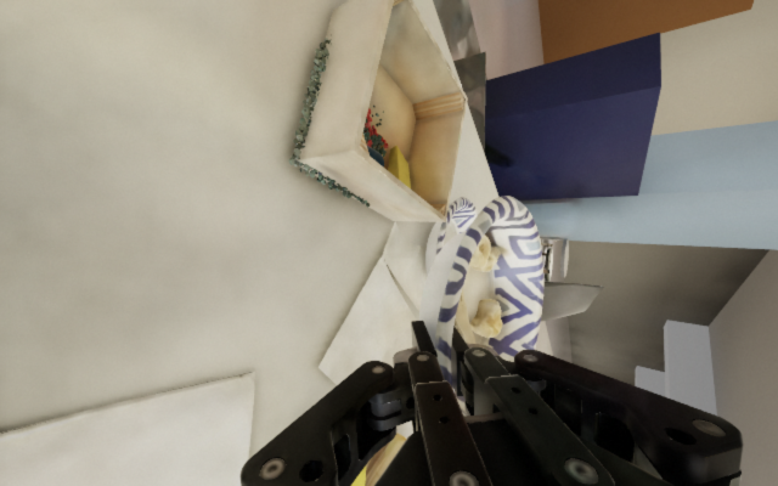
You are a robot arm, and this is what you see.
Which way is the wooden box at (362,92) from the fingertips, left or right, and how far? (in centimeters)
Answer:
3.8 to the left
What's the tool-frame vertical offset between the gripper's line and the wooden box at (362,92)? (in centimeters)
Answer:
14.3 up
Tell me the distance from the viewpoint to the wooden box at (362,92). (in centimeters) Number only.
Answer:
18.0
